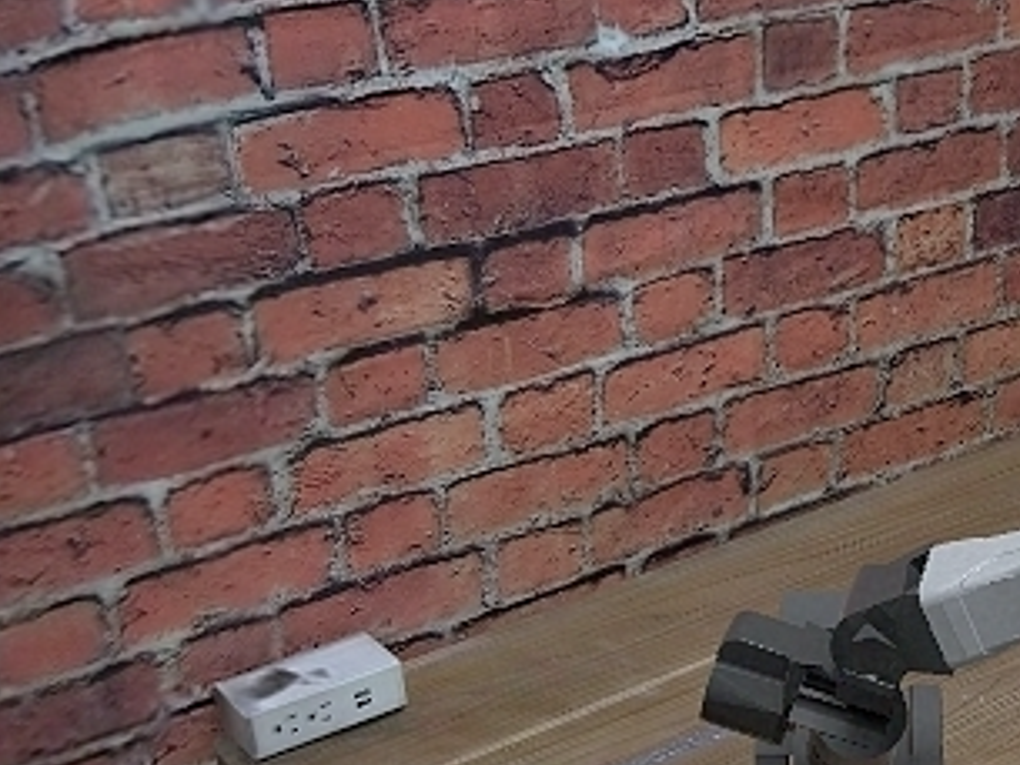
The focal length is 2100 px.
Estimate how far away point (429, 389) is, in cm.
177.8
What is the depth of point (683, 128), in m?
1.833
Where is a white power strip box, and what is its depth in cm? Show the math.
Location: (295, 693)
Endpoints: (223, 728), (401, 665)
Span in pixels = sqrt((401 - 223)^2 + (728 - 665)^2) = 189 px
Actual span ≈ 15.4 cm
Distance = focal length * actual span / span in pixels = 2100 * 15.4 / 189 = 171.1 cm
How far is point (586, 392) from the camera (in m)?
1.871
